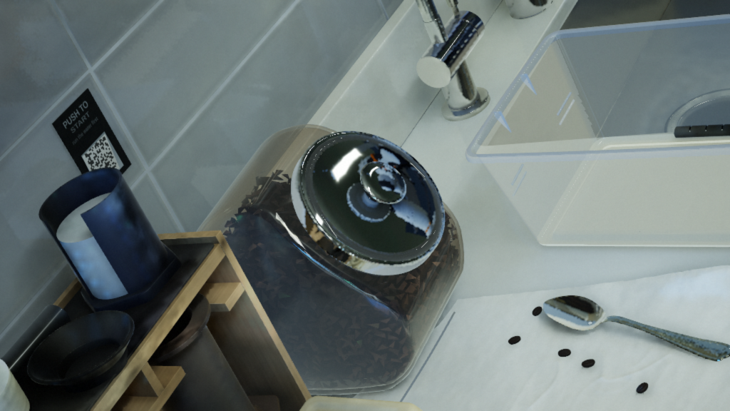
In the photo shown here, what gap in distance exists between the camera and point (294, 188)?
3.572ft

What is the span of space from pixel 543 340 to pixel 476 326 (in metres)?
0.071

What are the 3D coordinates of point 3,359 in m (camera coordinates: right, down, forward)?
(-0.256, 0.109, 0.996)

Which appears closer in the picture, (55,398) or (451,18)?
(55,398)

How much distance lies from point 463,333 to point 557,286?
0.088 m

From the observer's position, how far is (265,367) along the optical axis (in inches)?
44.77

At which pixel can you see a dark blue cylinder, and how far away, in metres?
(122, 222), 1.011 metres

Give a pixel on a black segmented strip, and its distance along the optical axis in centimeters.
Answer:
(712, 131), 125.5 centimeters

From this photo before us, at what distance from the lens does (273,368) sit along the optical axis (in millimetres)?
1133

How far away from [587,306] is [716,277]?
4.11 inches

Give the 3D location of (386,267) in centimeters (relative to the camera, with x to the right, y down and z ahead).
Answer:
(1.6, 4.7, 107.6)

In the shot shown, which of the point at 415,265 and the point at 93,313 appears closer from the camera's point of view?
the point at 93,313

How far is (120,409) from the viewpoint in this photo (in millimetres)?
1003

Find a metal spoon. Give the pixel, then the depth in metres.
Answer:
(566, 311), 1.139 metres

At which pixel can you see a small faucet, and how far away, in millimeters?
[460,41], 1458 millimeters

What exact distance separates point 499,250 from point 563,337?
15.7 centimetres

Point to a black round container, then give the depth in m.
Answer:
(112, 330), 0.996 m

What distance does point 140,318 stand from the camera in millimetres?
1013

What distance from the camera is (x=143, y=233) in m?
1.028

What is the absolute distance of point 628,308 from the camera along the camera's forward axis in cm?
112.0

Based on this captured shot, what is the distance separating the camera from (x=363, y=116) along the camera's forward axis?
1.429 metres

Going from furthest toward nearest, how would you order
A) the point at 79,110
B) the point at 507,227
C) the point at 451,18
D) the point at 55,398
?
the point at 451,18, the point at 507,227, the point at 79,110, the point at 55,398
